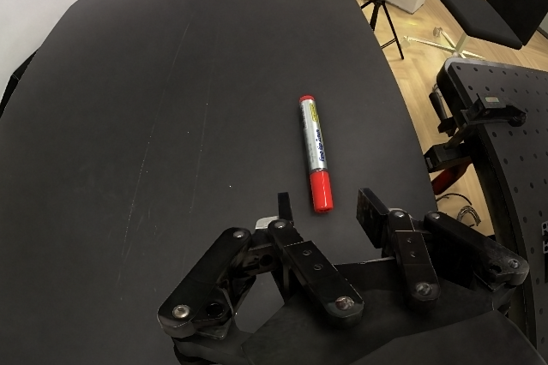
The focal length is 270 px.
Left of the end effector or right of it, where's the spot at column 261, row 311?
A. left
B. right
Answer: A.
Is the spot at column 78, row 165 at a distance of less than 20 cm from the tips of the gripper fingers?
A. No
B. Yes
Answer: A.
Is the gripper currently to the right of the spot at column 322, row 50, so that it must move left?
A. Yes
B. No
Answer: B.
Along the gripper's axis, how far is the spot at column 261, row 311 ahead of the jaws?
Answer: 0.4 in
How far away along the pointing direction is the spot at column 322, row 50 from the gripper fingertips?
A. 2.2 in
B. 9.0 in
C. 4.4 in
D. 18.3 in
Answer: B.
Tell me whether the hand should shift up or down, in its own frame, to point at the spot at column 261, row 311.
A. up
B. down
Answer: B.
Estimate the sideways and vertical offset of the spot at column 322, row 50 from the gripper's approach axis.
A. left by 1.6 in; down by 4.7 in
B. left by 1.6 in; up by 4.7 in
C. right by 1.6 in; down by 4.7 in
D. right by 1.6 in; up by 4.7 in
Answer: D.
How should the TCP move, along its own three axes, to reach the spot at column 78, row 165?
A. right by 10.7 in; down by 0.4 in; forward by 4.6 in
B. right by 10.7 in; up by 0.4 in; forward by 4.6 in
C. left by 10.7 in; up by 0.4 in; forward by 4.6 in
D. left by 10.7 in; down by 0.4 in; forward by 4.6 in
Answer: D.
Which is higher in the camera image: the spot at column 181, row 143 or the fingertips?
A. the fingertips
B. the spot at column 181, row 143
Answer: B.
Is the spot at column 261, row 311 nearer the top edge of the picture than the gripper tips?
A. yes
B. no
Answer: B.
